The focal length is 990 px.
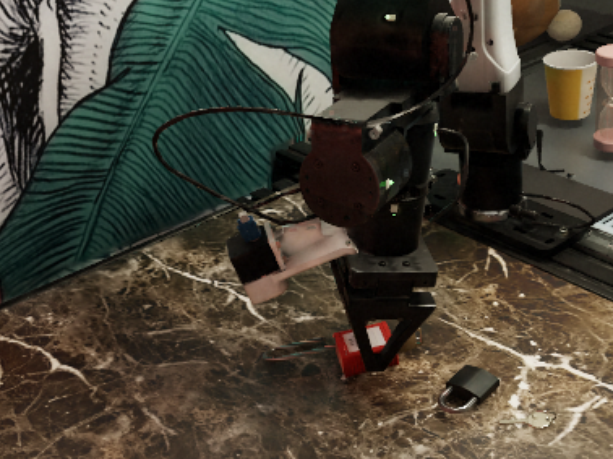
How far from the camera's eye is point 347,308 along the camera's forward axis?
2.333 feet

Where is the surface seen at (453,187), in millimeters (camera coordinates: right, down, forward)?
(155, -44, 1031)

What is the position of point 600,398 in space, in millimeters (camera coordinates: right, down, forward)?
(221, 127, 723)

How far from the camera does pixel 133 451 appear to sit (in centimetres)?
73.9

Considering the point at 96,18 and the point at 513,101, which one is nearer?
the point at 513,101

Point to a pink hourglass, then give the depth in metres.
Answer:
[608,132], 1.076 metres

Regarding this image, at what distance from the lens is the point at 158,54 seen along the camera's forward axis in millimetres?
1059

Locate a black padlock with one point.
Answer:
(469, 386)

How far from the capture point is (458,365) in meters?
0.781

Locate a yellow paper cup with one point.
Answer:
[561,80]

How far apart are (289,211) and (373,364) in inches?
12.89

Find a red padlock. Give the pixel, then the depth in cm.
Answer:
[349,354], 77.7 cm

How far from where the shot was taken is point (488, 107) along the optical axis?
879 mm

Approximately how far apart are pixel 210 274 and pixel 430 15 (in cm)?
39.4

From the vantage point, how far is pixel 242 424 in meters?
0.751

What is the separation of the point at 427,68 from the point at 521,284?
0.945ft

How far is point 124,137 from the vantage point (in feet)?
3.495

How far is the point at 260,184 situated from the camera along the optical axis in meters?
1.204

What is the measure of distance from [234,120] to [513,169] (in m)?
0.357
